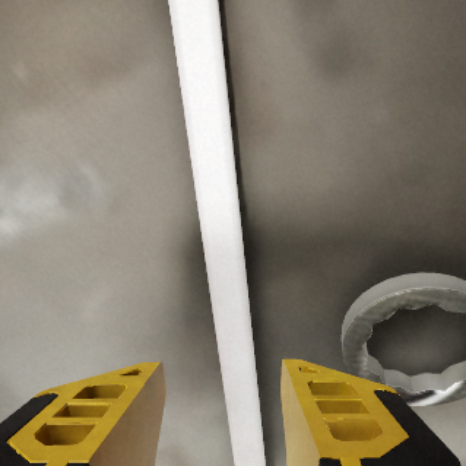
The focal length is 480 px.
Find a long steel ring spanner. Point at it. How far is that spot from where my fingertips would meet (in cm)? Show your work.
Where the fingertips would meet: pixel (224, 378), depth: about 15.2 cm
Long steel ring spanner: pixel (199, 29), depth: about 15.0 cm
Forward = object depth - fingertip depth = 15.0 - 15.2 = -0.2 cm
Right of the fingertips: about -0.8 cm
Down from the fingertips: about -10.9 cm
Straight-line distance = sqrt(forward^2 + right^2 + down^2) = sqrt((-0.2)^2 + (-0.8)^2 + (-10.9)^2) = 10.9 cm
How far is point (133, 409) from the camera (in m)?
0.12
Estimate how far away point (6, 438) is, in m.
0.10
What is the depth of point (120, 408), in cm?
11.1
